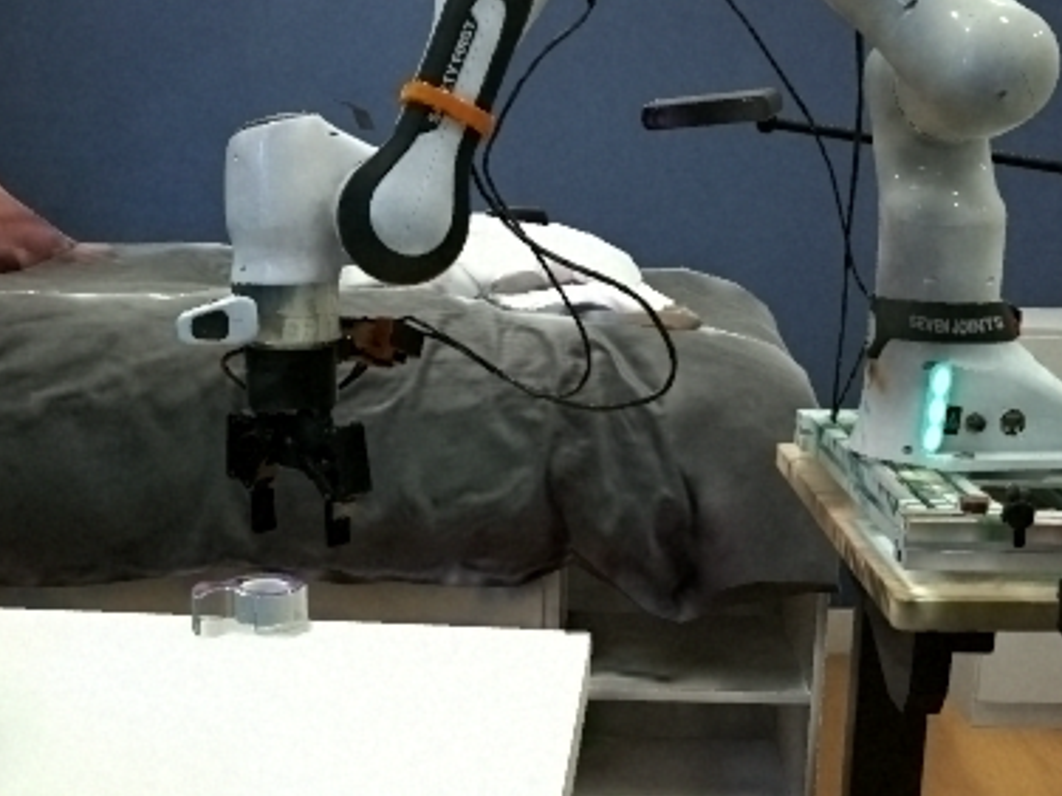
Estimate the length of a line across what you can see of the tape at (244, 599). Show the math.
Physical size ≈ 7.2 cm
Edge pixels: (192, 604), (307, 604)
Size in pixels = 307 − 192 = 115 px
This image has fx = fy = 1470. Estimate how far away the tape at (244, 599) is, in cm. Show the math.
Distance from the camera = focal length × physical size ÷ size in pixels = 1470 × 7.2 ÷ 115 = 92.0 cm
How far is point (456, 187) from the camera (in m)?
1.11
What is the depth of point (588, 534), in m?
2.13
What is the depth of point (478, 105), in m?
1.11
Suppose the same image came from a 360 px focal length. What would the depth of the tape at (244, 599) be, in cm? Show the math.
Distance from the camera = focal length × physical size ÷ size in pixels = 360 × 7.2 ÷ 115 = 22.5 cm
